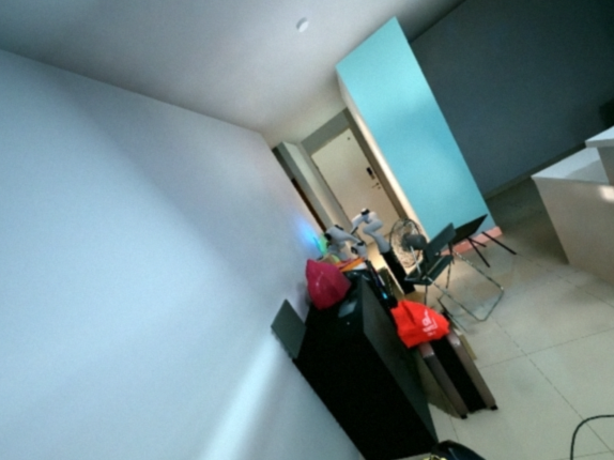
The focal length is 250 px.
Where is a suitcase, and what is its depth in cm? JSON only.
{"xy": [446, 367], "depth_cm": 141.7}
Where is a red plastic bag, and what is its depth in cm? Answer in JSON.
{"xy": [319, 279], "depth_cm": 180.6}
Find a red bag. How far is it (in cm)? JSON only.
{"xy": [415, 315], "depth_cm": 146.7}
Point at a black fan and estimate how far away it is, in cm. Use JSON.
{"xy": [414, 242], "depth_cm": 228.2}
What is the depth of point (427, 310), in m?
1.524
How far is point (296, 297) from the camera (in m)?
1.931
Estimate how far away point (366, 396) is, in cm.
143.6
